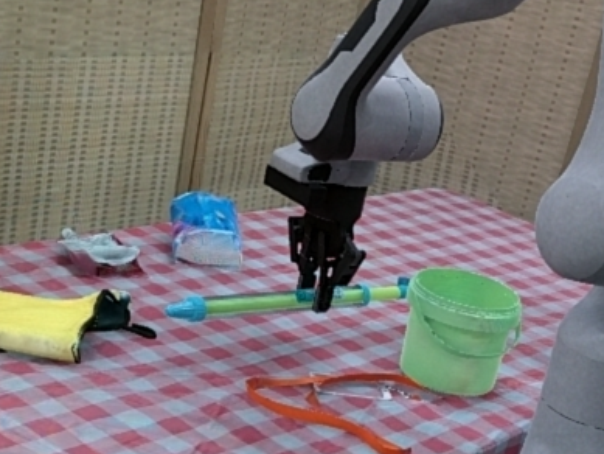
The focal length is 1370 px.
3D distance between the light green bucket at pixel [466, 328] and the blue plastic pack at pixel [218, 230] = 0.4 m
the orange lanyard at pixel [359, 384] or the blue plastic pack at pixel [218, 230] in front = the orange lanyard
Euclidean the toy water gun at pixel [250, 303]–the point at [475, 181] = 1.2 m
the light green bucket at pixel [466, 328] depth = 1.7 m
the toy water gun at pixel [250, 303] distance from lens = 1.7 m
